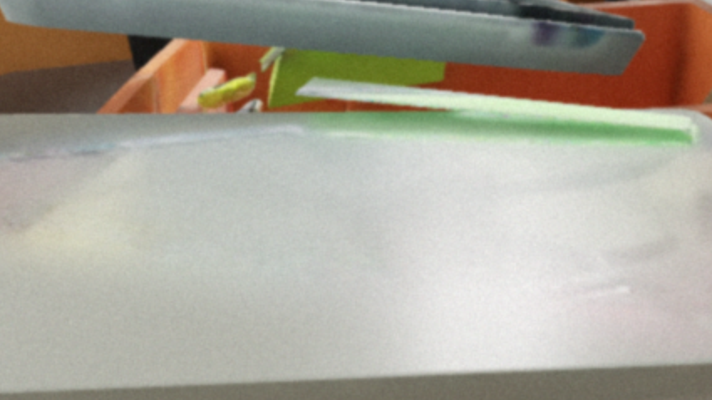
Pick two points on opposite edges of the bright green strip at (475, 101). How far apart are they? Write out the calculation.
Real size ≈ 15.9 cm
Opposite edges: (303, 85), (691, 122)
Size in pixels = √((691 - 303)² + (122 - 85)²) = 390 px
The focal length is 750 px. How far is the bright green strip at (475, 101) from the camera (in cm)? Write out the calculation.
Depth = focal length · real size / size in pixels = 750 · 15.9 / 390 = 30.6 cm
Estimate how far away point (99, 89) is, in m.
1.007
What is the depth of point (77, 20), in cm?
28.9
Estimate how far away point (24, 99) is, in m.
0.976
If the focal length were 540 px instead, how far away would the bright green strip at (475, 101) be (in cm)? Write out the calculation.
Depth = focal length · real size / size in pixels = 540 · 15.9 / 390 = 22.0 cm
